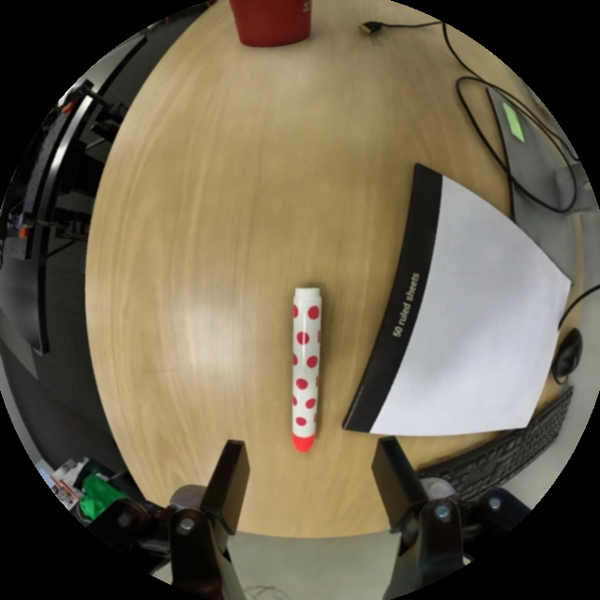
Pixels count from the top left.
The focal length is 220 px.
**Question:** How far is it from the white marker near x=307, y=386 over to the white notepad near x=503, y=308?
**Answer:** Approximately 18 centimetres

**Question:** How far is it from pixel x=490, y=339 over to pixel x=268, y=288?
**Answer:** Approximately 19 centimetres

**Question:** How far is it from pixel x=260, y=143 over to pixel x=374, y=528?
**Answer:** Approximately 48 centimetres

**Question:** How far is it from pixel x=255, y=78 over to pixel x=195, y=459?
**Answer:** Approximately 37 centimetres

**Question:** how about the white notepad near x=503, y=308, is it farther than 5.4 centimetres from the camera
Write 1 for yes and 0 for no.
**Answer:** 1

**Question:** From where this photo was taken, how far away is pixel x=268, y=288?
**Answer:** Approximately 14 centimetres

